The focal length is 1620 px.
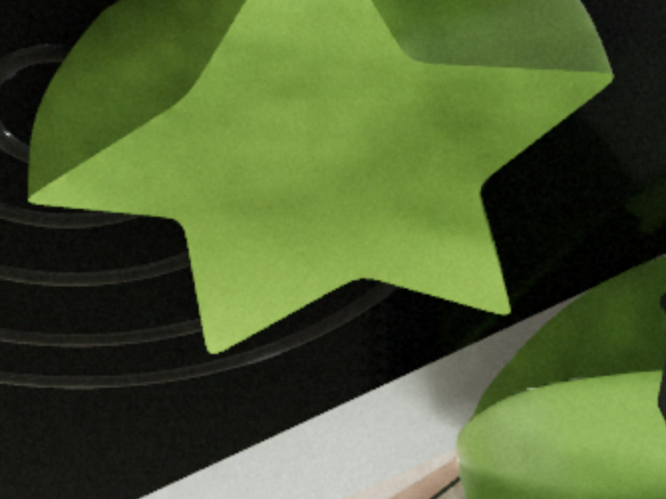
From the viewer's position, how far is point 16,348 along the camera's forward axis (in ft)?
0.606

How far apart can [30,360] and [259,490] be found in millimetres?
39

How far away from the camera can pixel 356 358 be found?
0.190 meters

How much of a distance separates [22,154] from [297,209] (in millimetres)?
41

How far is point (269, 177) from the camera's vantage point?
0.425 ft

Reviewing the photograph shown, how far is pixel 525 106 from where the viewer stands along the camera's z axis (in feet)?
0.412

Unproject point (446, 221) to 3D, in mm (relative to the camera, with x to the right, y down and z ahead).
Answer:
(9, -2, 135)

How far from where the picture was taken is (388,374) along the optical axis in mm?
192

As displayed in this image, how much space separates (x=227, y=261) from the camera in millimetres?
137

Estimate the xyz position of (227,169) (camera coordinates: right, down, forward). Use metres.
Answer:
(-0.008, -0.006, 0.129)

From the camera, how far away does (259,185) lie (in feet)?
0.427

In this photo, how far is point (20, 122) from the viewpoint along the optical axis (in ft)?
0.521
